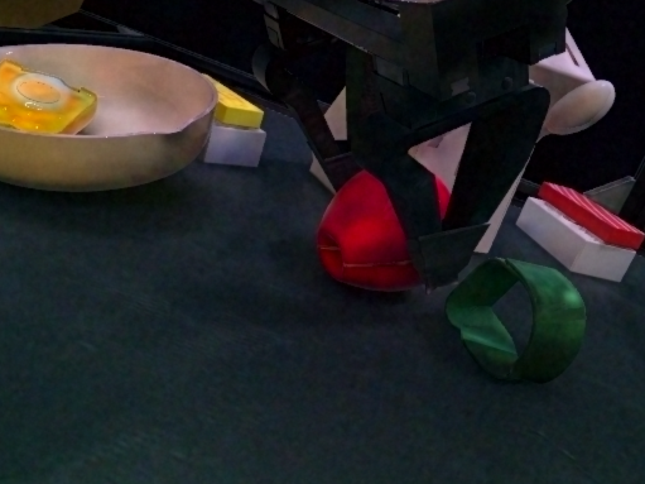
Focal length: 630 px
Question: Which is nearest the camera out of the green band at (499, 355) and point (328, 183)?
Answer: the green band at (499, 355)

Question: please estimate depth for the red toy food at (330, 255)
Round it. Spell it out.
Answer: twenty-five centimetres

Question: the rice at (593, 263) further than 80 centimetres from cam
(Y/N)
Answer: N

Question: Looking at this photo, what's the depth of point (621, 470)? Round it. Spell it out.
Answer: twenty centimetres

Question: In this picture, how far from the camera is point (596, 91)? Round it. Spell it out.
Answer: twenty-eight centimetres

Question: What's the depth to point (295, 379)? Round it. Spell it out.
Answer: nineteen centimetres

